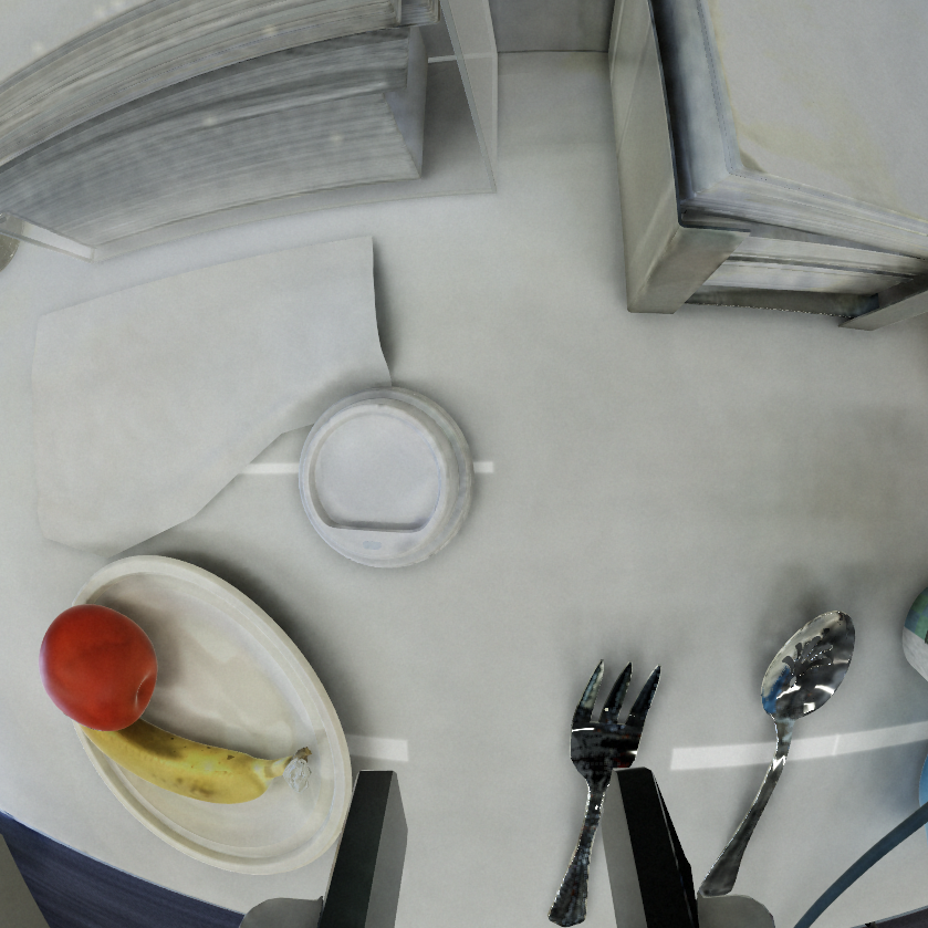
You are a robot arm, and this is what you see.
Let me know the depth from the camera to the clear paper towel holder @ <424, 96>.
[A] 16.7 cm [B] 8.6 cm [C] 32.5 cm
A
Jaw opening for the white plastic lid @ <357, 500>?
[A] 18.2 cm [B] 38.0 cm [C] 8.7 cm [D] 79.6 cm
C
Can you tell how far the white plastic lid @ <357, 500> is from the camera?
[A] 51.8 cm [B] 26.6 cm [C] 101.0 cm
B
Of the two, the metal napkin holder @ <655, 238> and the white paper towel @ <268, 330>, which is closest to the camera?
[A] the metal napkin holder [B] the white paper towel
A
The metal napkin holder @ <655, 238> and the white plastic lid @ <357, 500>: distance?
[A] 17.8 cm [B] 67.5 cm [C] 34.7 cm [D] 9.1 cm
A
